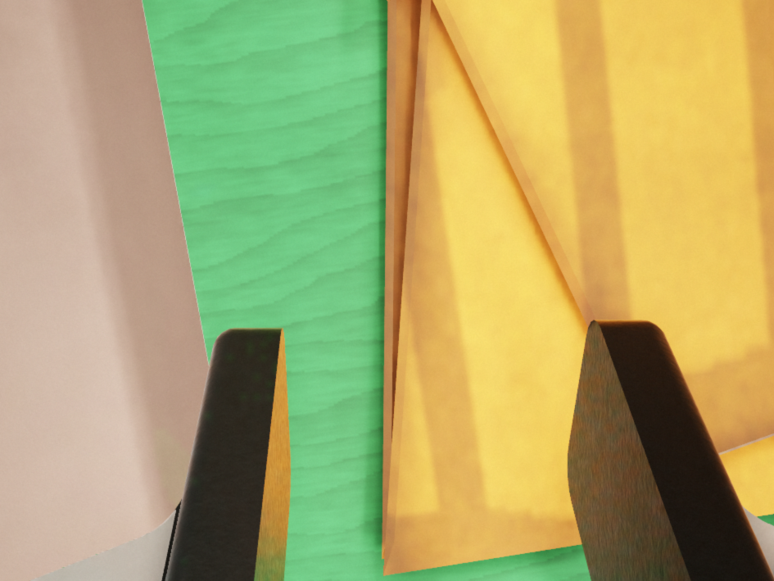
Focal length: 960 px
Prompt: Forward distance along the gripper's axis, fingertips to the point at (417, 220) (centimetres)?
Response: Projected onto the approach axis, the distance from the fingertips to the point at (417, 220) comes to 4.7 centimetres.

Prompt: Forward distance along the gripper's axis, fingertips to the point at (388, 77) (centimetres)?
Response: Projected onto the approach axis, the distance from the fingertips to the point at (388, 77) comes to 6.2 centimetres.

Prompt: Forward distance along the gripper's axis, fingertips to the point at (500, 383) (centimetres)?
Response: Projected onto the approach axis, the distance from the fingertips to the point at (500, 383) comes to 3.7 centimetres.

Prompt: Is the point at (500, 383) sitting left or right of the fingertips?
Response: Relative to my fingers, the point at (500, 383) is on my right.

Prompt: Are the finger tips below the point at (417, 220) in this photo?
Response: Yes.

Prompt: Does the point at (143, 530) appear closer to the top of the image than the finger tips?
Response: No.

